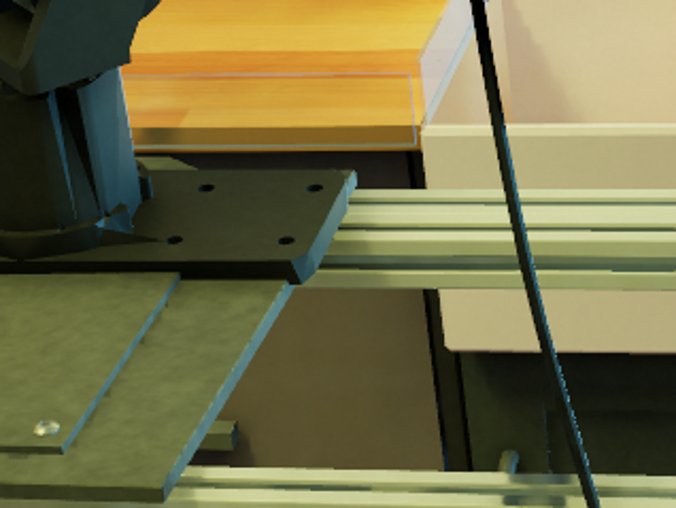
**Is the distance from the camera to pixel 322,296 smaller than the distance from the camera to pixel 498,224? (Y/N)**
N

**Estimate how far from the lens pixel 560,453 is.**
147 centimeters

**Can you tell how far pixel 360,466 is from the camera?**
150 centimeters

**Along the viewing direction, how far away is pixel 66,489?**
102 centimeters

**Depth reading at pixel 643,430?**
146 centimeters

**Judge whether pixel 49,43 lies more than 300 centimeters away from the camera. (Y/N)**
N

